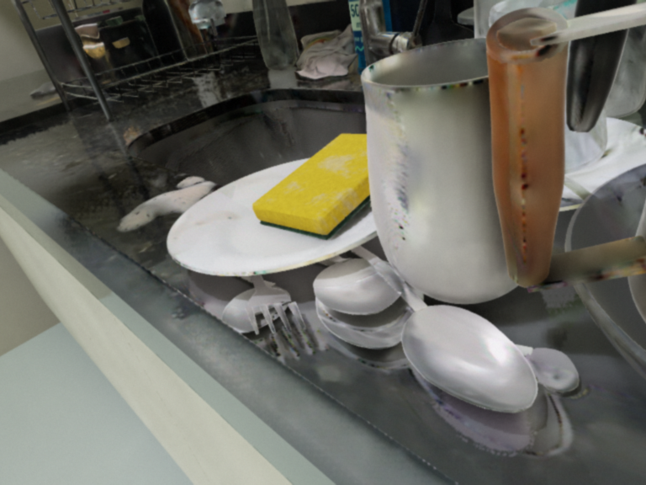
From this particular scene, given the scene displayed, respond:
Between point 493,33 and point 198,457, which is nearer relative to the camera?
point 493,33

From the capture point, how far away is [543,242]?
0.570 feet

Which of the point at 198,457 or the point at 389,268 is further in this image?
the point at 198,457

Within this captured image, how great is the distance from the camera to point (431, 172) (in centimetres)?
19.1

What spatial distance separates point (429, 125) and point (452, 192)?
1.15 inches

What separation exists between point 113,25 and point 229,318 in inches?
37.85

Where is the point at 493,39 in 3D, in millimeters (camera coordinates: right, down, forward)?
(53, -63, 143)

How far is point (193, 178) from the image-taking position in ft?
1.59

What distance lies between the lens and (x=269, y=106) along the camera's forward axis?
81.7 cm

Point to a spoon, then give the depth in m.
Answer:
[345,279], 0.269 m

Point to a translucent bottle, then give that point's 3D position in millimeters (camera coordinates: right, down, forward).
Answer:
(267, 12), at (-99, -410, 848)

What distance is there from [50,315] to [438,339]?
2.15m

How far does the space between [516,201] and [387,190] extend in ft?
0.20

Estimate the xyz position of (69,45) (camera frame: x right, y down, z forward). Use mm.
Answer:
(-572, -446, 1101)

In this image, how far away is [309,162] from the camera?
375mm

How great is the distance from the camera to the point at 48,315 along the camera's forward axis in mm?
1995

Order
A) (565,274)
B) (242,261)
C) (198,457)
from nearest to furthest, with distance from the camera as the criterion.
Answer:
(565,274)
(242,261)
(198,457)

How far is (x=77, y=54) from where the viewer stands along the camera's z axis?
76.4cm

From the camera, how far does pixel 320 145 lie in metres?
0.80
